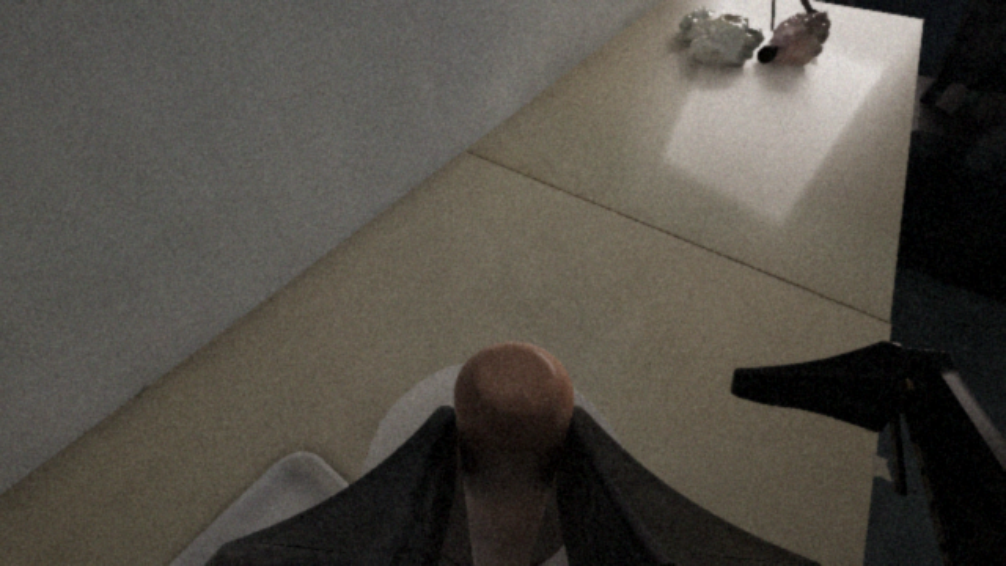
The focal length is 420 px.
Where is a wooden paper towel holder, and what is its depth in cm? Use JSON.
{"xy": [524, 418], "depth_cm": 8.1}
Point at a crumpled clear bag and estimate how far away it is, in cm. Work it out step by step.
Position in the image: (730, 46)
Edges: (715, 64), (725, 14)
Span in the image = sqrt((725 - 715)^2 + (64 - 14)^2) = 51 px
True span ≈ 11.5 cm
Distance from the camera = focal length * true span / span in the image = 420 * 11.5 / 51 = 94.7 cm
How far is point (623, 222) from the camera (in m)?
0.661
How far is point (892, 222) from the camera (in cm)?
67.1
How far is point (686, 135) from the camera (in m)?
0.825
